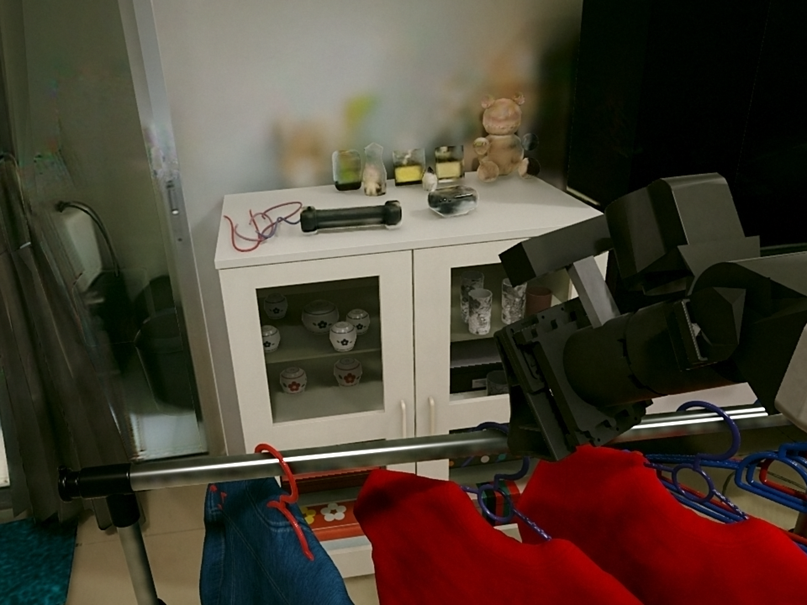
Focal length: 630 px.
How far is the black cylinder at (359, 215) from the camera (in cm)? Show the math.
Physical size: about 21.0 cm
Endpoints: (300, 220), (401, 213)
Size in the image = sqrt((401 - 300)^2 + (220 - 213)^2) = 101 px
Distance from the camera = focal length * physical size / size in the image = 630 * 21.0 / 101 = 131.0 cm
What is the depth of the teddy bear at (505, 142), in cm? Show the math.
Physical size: about 19.1 cm
Endpoints: (501, 99), (508, 174)
Size in the image = sqrt((508 - 501)^2 + (174 - 99)^2) = 75 px
Distance from the camera = focal length * physical size / size in the image = 630 * 19.1 / 75 = 160.4 cm
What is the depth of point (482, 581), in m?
0.69
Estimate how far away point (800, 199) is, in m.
1.54
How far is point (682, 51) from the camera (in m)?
1.23
